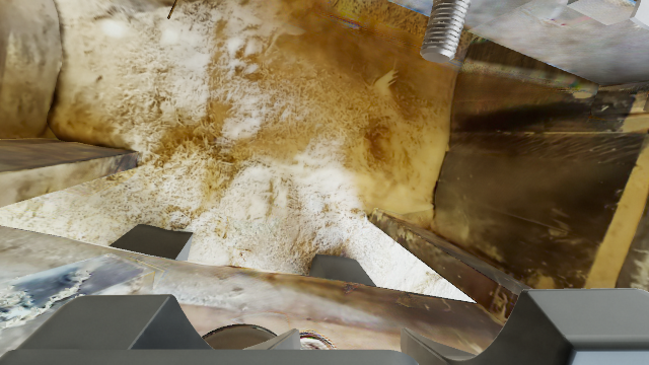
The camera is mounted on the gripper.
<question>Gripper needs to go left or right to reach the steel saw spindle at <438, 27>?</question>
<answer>Right</answer>
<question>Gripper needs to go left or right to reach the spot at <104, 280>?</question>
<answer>Left</answer>
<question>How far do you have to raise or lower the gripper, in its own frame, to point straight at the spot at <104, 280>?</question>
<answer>Down 0.036 m</answer>
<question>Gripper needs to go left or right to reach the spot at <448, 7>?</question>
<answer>Right</answer>
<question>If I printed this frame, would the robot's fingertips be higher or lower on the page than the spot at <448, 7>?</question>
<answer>Lower</answer>
